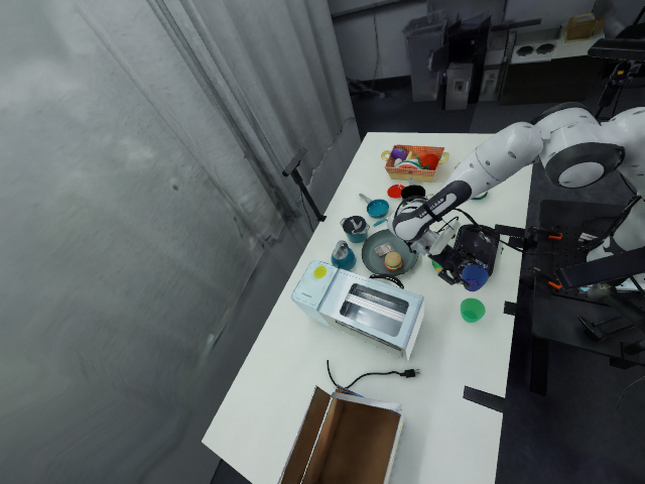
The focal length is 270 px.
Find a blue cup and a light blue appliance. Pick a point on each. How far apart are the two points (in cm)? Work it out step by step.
Blue cup: pixel (473, 273), depth ≈ 95.5 cm
Light blue appliance: pixel (333, 284), depth ≈ 101.2 cm
Difference in the image plane ≈ 48.8 cm
Depth difference = 101.2 - 95.5 = 5.7 cm
Total distance = √(difference in the image plane² + depth difference²) = √(48.8² + 5.7²) = 49.1 cm
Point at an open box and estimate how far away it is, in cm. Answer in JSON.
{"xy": [359, 421], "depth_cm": 92.0}
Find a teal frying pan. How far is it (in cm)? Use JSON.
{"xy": [376, 208], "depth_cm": 141.9}
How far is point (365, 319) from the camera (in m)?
1.00
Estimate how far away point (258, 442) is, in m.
0.97
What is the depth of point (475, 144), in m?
1.47
